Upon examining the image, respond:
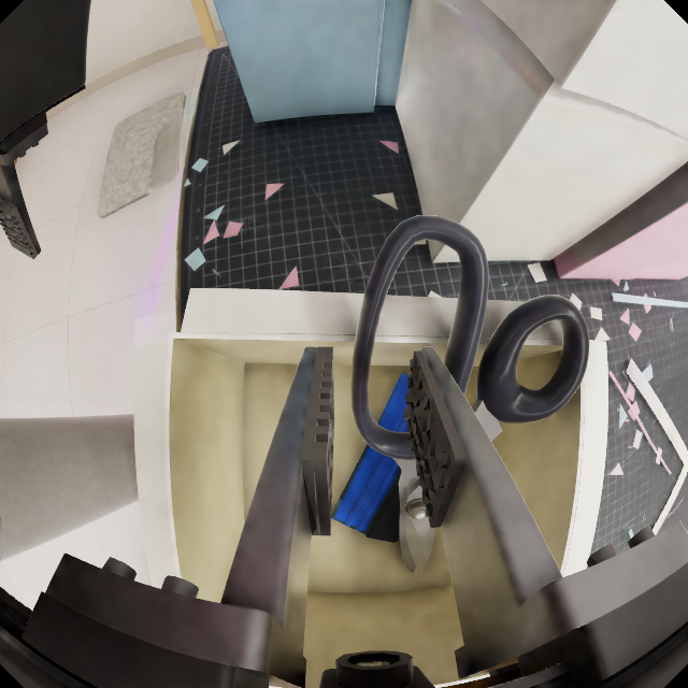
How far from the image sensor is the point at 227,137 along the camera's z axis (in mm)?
232

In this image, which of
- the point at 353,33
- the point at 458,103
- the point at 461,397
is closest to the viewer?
the point at 461,397

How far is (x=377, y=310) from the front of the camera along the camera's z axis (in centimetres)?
8.8

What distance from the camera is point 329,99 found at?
212mm

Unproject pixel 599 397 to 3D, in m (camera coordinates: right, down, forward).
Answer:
(0.105, 0.022, 0.103)

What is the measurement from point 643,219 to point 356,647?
0.909 ft

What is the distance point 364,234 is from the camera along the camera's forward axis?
0.708ft

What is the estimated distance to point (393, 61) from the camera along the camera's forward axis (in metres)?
0.18

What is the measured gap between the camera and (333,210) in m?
0.22

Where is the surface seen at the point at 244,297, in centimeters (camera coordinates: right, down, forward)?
(-3.5, -1.6, 10.8)

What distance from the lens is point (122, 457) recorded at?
415 millimetres

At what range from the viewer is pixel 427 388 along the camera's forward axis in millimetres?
68

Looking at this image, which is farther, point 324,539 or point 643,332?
point 643,332

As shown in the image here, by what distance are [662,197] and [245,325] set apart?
211 mm

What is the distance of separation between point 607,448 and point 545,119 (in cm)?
24.7

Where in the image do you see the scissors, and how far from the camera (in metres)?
[388, 257], 0.083 metres

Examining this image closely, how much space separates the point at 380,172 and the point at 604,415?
0.22 metres

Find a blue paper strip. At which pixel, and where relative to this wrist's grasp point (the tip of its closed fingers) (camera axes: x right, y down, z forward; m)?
(649, 300), offset (0.284, -0.053, 0.122)

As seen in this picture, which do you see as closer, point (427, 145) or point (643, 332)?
point (427, 145)
